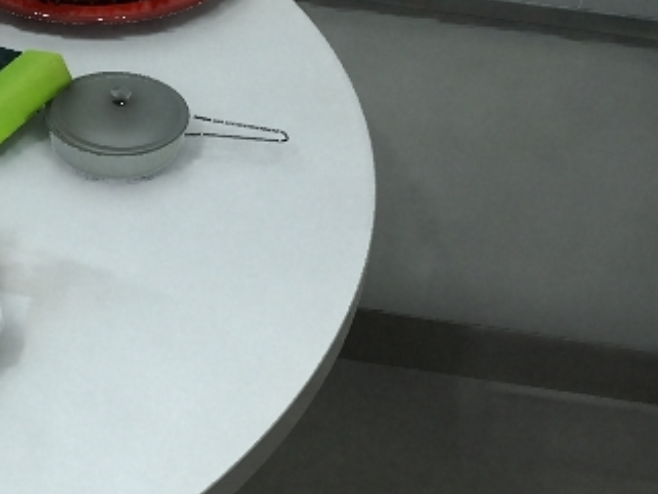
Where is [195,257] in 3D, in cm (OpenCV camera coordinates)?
(-8.4, 0.6, 86.8)

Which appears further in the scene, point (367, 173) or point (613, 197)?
point (613, 197)

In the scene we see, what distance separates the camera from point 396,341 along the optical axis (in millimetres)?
1806

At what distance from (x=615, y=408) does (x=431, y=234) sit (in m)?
0.365

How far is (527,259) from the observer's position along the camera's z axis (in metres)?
1.706

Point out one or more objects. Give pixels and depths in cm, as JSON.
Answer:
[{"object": "green bottle", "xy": [29, 83], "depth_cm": 91.5}]

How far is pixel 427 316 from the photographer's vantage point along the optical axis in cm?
177.9

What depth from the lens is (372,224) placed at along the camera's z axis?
0.913 m

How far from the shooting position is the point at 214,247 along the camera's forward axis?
877 millimetres

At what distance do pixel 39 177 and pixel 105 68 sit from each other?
5.43 inches

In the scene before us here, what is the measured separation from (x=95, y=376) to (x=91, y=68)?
31.3 centimetres

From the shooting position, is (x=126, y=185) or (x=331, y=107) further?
(x=331, y=107)

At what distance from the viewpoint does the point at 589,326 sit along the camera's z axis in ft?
5.805

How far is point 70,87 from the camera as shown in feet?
3.097

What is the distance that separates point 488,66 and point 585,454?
535 millimetres

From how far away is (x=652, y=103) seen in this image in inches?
61.00

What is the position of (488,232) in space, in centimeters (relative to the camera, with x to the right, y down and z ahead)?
(19.2, -1.7, 168.3)
